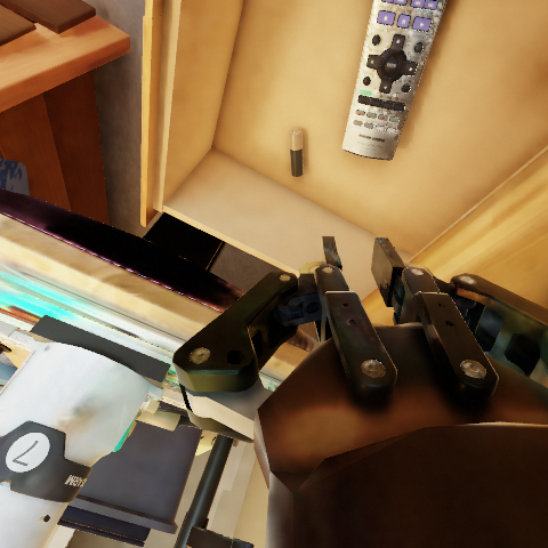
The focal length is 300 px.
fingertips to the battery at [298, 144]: 7.7 inches
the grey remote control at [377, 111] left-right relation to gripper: right
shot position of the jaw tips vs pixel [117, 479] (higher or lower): higher
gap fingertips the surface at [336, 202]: 8.6 inches
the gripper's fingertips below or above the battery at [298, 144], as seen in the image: below
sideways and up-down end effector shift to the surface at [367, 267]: right: 2.0 inches / down: 3.8 inches
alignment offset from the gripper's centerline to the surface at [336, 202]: right: 0.7 inches / down: 1.3 inches
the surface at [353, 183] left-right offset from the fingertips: right: 1.3 inches
